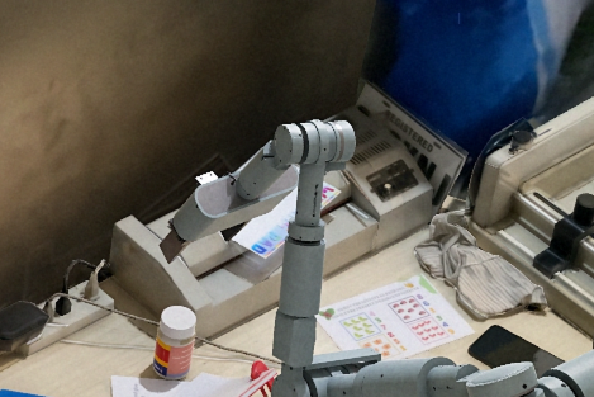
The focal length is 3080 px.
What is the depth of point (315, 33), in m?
5.265
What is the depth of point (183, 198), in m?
5.230
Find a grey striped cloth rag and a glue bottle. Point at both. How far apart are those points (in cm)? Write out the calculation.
Grey striped cloth rag: at (460, 259), depth ≈ 487.5 cm
Glue bottle: at (170, 353), depth ≈ 460.5 cm
Offset across the image ≈ 47.7 cm
Depth offset = 487.5 - 460.5 = 27.0 cm
Distance = √(offset across the image² + depth offset²) = √(47.7² + 27.0²) = 54.8 cm
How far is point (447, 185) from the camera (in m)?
4.937
